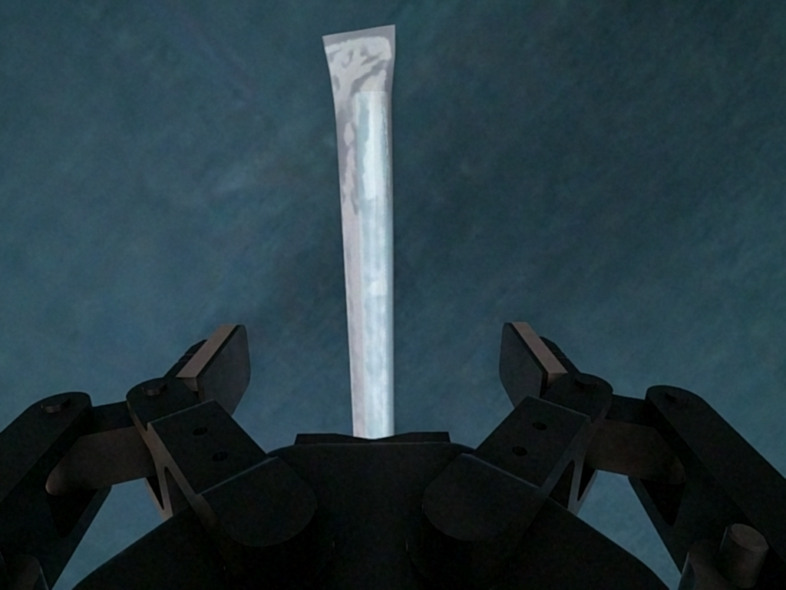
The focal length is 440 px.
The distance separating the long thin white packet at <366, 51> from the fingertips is 0.094m.
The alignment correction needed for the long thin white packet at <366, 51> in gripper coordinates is 0.002m left and 0.093m up.
